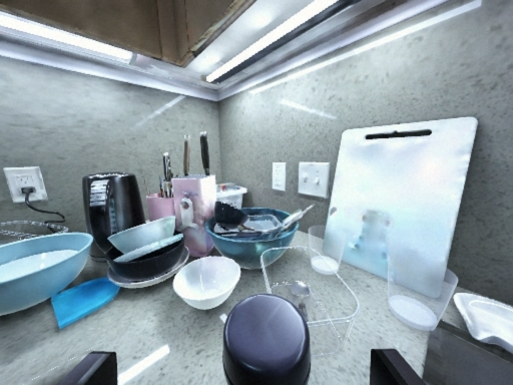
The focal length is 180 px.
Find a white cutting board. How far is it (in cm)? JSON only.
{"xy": [389, 198], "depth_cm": 42.6}
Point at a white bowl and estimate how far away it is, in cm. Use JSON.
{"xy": [208, 280], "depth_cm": 40.0}
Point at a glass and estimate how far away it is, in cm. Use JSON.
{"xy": [423, 310], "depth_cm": 28.6}
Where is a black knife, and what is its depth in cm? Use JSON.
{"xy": [204, 140], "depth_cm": 52.0}
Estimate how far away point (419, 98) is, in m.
0.397
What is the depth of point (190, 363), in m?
0.255
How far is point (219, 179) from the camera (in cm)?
106.3
